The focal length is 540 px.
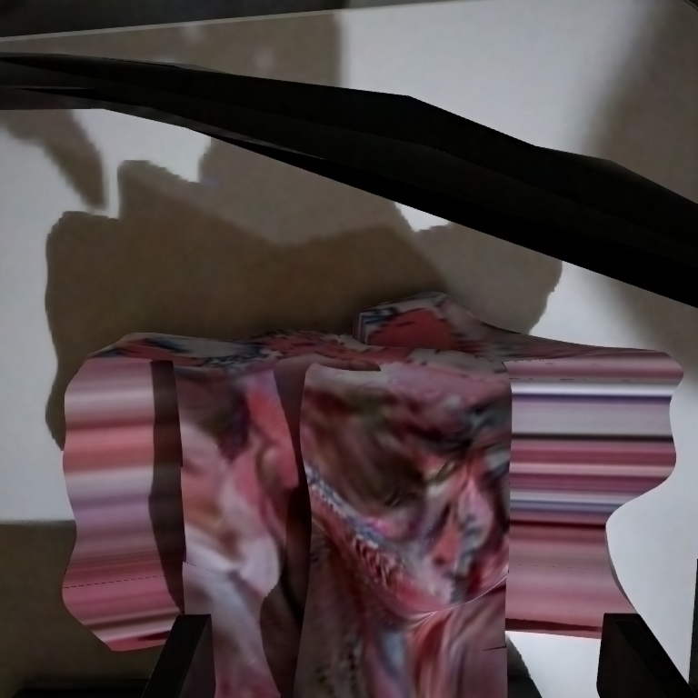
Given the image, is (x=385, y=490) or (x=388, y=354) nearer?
(x=385, y=490)

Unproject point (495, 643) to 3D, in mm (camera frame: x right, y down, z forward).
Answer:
(46, 92, 168)

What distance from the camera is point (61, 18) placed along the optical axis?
662mm

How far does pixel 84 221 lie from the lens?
23.1cm

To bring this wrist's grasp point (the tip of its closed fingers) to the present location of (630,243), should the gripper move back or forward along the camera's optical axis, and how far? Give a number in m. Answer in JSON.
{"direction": "back", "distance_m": 0.114}

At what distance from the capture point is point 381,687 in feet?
0.450

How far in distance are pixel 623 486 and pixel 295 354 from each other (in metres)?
0.131

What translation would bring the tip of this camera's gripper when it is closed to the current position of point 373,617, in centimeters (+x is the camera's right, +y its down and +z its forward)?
(-0.6, 0.7, 0.9)

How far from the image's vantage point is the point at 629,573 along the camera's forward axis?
0.280 m

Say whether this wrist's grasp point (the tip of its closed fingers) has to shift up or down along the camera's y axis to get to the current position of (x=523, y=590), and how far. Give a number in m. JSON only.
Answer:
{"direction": "down", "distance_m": 0.031}

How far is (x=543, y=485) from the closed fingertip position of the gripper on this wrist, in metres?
0.093

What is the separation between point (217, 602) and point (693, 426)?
0.234 meters

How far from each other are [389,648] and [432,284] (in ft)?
0.495

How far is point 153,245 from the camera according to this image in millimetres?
234

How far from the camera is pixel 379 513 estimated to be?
127mm

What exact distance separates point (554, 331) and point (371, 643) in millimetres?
165

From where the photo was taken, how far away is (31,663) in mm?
280

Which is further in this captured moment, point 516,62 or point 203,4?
point 203,4

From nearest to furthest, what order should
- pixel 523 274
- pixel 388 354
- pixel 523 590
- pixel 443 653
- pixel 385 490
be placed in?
pixel 385 490, pixel 443 653, pixel 388 354, pixel 523 590, pixel 523 274

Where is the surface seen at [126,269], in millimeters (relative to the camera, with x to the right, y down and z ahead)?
(-98, -35, 236)

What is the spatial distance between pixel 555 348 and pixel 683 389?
0.103 m

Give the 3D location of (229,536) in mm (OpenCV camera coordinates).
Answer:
(-35, 54, 156)

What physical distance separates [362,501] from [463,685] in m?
0.079

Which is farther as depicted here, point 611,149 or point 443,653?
point 611,149

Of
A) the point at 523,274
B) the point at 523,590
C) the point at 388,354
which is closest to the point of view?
the point at 388,354

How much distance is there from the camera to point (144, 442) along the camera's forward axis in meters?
0.193

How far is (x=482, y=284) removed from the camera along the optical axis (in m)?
0.243
